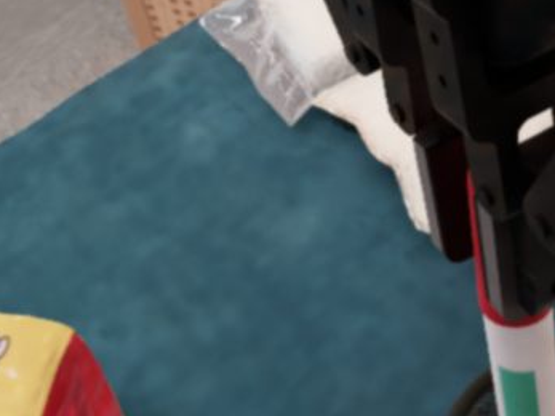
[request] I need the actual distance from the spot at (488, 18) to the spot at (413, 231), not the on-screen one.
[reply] about 304 mm
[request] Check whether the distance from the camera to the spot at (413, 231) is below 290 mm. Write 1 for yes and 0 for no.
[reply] 0
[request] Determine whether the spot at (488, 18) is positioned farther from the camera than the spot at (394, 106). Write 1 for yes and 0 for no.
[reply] 0
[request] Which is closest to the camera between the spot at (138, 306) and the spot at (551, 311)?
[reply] the spot at (551, 311)
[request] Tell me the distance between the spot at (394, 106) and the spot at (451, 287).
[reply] about 235 mm
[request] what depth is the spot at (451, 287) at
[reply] about 454 mm
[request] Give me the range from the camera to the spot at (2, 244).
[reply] about 513 mm
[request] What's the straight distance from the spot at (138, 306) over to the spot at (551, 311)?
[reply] about 251 mm
